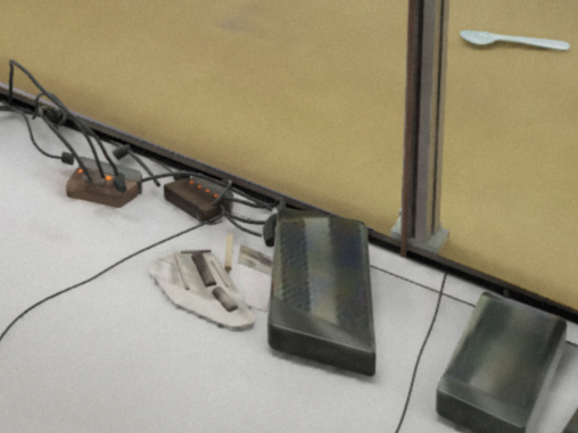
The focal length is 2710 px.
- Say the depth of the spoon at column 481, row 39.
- approx. 13.0 feet
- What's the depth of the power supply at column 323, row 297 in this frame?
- approx. 11.4 feet
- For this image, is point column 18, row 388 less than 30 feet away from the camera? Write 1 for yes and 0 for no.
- 1
